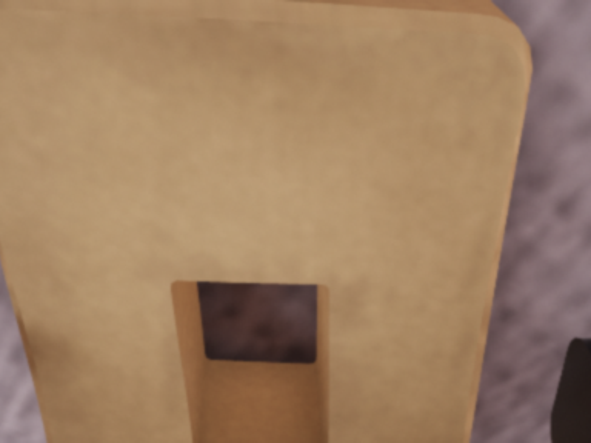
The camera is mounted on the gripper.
**Does the gap between the lens and pixel <125, 305> exceed 14cm?
(1) Yes
(2) No**
2

**Depth to pixel <448, 334>, please.
(1) 21cm
(2) 80cm
(3) 11cm
(4) 42cm**
3

**Camera distance of pixel <250, 43>?
(1) 5cm
(2) 9cm**
2

**the depth at pixel <106, 277>?
(1) 41cm
(2) 26cm
(3) 16cm
(4) 10cm**
4

